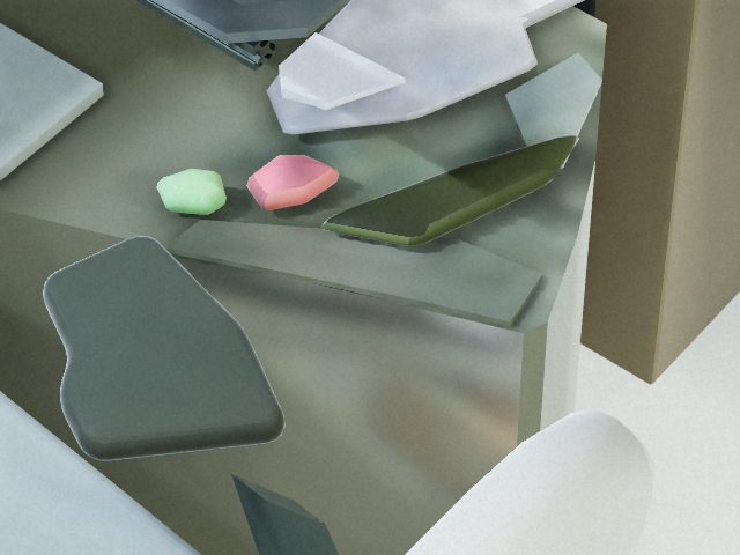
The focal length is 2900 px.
the surface at 383,2 camera distance:
2.0 m
Euclidean distance the long board seen at 487,287 to the green faceted block seen at 190,184:
0.2 m
line length the reddish faceted block seen at 300,172 to the surface at 414,106:
0.1 m
the green faceted block seen at 190,184 z distance from camera:
1.8 m
